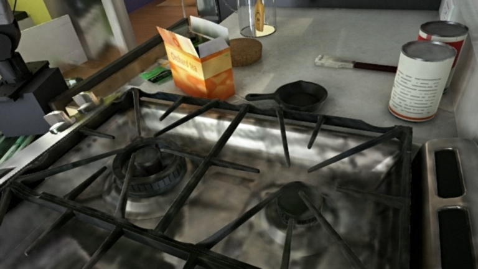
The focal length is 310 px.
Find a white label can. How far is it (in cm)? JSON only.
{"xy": [415, 78], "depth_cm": 47.0}
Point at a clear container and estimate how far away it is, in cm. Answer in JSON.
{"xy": [254, 25], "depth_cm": 85.4}
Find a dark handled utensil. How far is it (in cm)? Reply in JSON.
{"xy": [331, 61], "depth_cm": 69.2}
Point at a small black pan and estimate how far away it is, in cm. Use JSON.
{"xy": [308, 93], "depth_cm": 60.9}
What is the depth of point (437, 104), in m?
0.50
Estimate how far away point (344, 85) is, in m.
0.63
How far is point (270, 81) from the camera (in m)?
0.67
